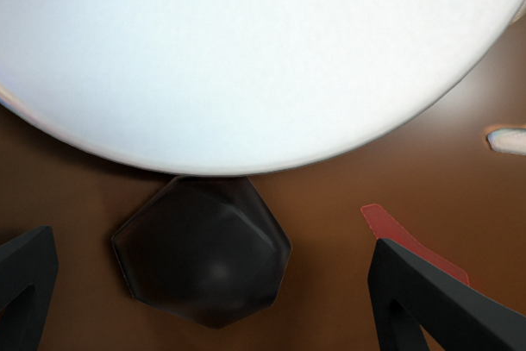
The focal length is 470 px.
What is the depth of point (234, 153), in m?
0.11
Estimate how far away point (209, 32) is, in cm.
10.9
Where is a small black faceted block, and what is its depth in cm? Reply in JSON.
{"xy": [196, 268], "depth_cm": 13.0}
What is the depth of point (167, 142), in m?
0.11
